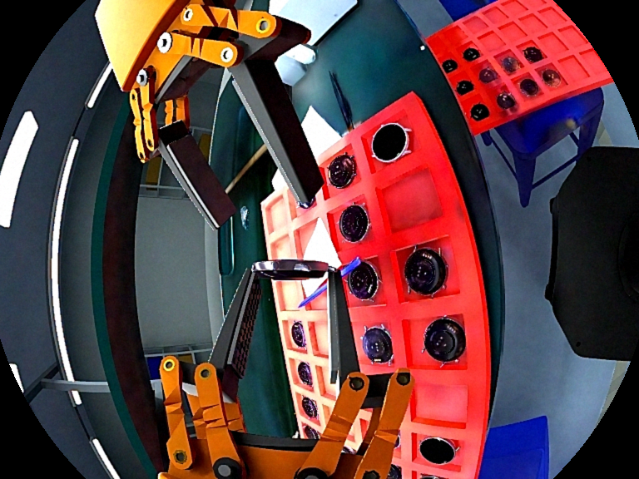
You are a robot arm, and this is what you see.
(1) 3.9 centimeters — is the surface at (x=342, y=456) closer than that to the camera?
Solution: No
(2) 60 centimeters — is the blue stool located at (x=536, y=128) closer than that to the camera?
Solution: Yes
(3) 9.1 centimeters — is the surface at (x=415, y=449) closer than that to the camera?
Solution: No
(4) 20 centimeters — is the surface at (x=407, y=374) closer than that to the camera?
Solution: Yes
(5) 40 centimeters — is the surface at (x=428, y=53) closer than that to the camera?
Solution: Yes
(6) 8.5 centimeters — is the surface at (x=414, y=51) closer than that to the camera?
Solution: No
